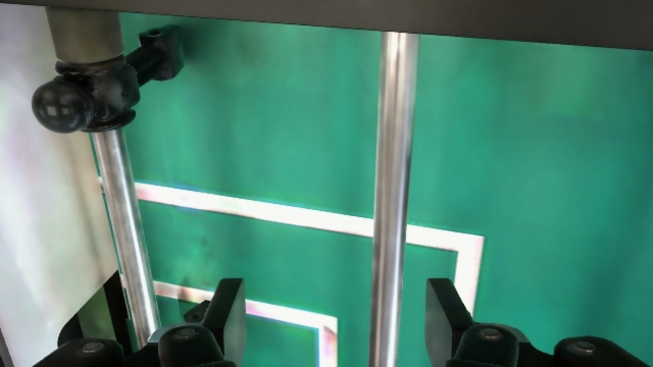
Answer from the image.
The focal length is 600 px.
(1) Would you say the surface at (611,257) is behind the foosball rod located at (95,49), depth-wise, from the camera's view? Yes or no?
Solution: yes
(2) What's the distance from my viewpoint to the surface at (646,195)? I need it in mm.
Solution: About 318mm from the camera.
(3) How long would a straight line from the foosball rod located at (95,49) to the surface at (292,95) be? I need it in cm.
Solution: Close to 11.6cm.
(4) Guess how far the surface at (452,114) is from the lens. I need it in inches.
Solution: I'd say 12.9in.
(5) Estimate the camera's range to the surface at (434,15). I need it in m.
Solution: 0.197m, roughly.
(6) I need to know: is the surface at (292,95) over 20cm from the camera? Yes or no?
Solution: yes
